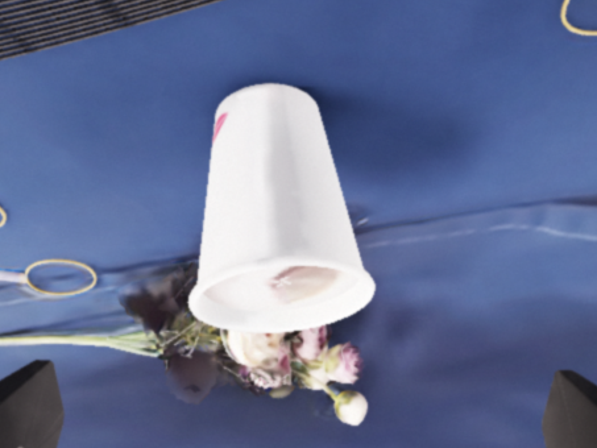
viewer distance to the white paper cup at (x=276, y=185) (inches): 9.4
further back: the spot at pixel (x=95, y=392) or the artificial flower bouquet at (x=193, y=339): spot at pixel (x=95, y=392)
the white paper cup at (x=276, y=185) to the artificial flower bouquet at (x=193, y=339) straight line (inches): 6.7
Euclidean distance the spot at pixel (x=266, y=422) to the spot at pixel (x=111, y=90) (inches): 13.1
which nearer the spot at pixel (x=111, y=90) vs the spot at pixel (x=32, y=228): spot at pixel (x=111, y=90)
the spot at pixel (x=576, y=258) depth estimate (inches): 17.1
